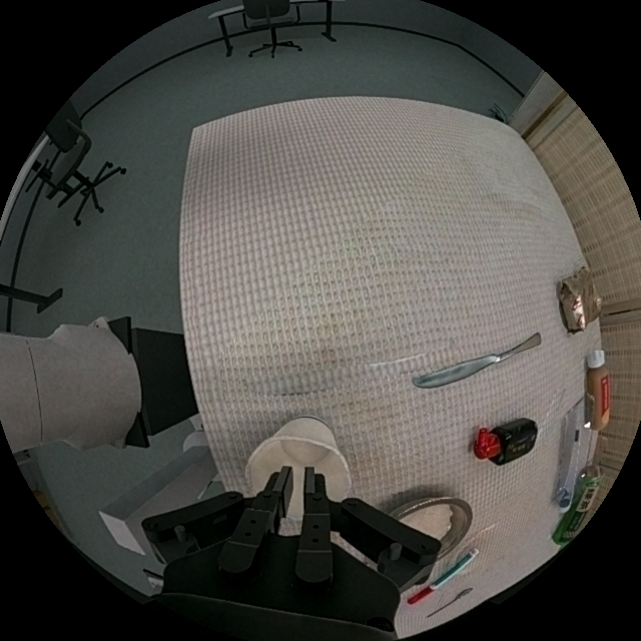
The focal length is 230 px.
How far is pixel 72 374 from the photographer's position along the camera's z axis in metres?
0.127

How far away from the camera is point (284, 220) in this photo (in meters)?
0.241

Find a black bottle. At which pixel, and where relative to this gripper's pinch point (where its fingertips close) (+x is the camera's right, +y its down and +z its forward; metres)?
(517, 443), offset (0.248, 0.033, 0.042)

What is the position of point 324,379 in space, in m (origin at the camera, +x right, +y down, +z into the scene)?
(0.003, 0.057, 0.220)

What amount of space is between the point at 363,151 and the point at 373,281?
194mm

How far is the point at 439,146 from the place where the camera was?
0.859ft

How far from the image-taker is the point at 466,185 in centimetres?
25.2

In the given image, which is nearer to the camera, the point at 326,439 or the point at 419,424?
the point at 326,439

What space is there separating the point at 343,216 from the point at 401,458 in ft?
0.900

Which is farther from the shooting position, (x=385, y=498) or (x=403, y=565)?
(x=385, y=498)

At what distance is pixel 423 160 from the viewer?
256 millimetres

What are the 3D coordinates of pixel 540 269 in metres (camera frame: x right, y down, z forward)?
(0.342, -0.079, 0.238)

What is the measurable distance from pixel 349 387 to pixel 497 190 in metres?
0.377

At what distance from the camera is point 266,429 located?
0.213 metres

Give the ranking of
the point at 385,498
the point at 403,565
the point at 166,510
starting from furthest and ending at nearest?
the point at 166,510
the point at 385,498
the point at 403,565

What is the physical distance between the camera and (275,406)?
0.216m

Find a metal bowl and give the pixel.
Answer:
(459, 528)

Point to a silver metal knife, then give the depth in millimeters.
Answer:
(421, 381), 218 millimeters

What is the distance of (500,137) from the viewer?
10.90 inches

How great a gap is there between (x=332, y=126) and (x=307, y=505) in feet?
1.390

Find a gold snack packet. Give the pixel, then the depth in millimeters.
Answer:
[576, 302], 196 millimeters
